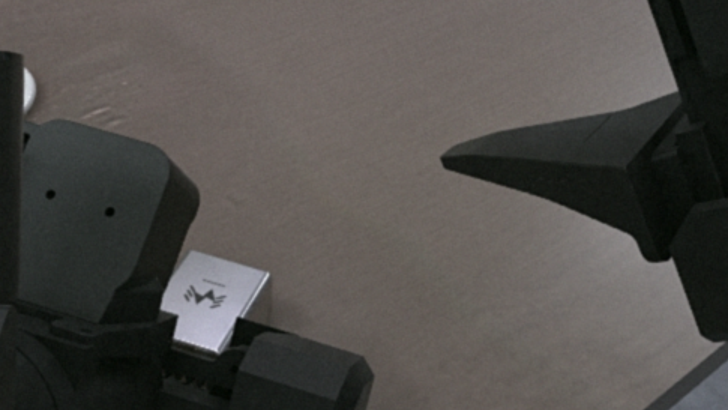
(1) How much greater is the camera distance to the spot at pixel x=566, y=350 than to the spot at pixel x=709, y=268?
Solution: 22.3 cm
(2) How much greater is the camera distance to the spot at pixel x=395, y=122 than to the spot at pixel x=92, y=161?
Solution: 27.8 cm
(3) How much greater is the camera distance to the spot at pixel x=367, y=131 than to the spot at pixel x=635, y=137?
Solution: 32.2 cm
(4) What is the distance between the camera and the spot at pixel x=649, y=158?
Solution: 25.3 cm
